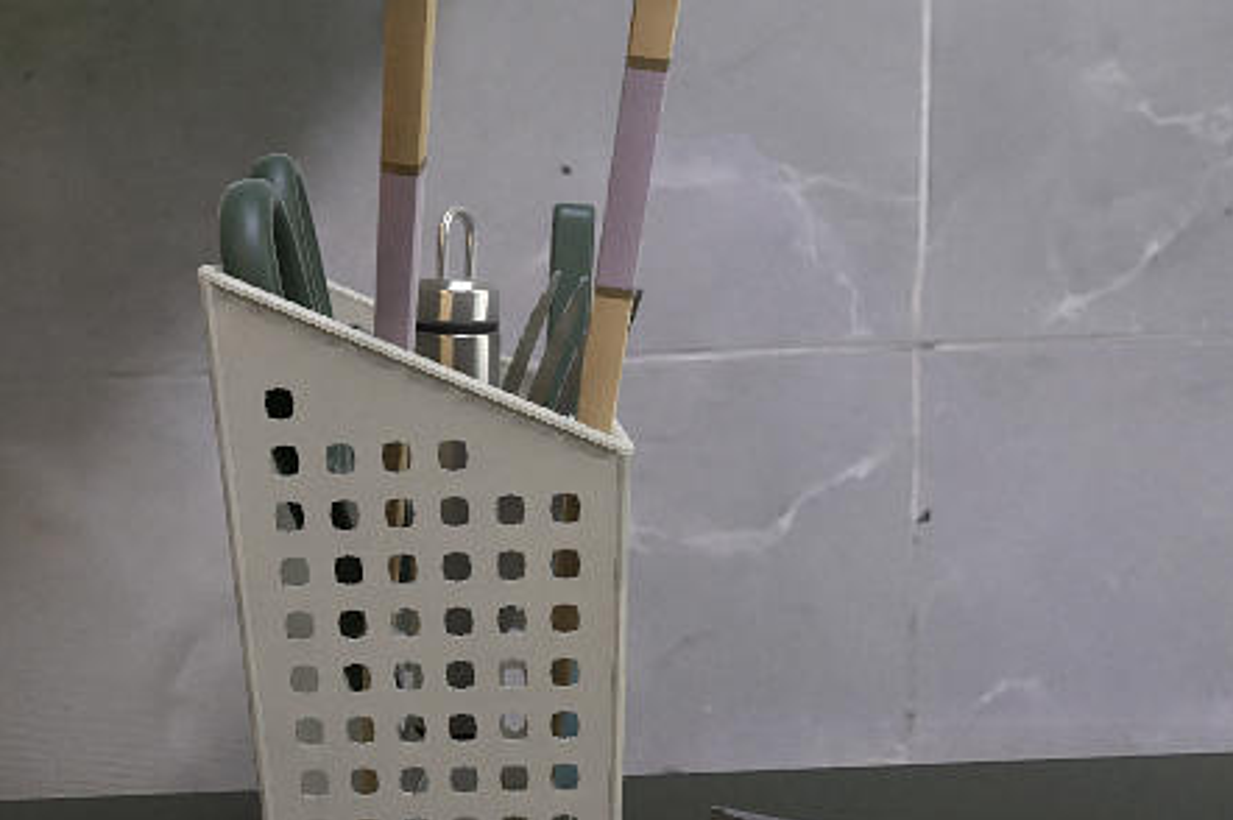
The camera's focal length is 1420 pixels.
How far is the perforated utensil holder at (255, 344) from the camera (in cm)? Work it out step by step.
True span ≈ 7.1 cm
Edges: (242, 643), (627, 597)
Span in pixels = sqrt((627 - 242)^2 + (643 - 597)^2) = 388 px
Distance from the camera = focal length * true span / span in pixels = 1420 * 7.1 / 388 = 26.0 cm
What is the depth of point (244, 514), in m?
0.256
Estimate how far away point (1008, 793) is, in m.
0.446
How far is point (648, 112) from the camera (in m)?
0.227
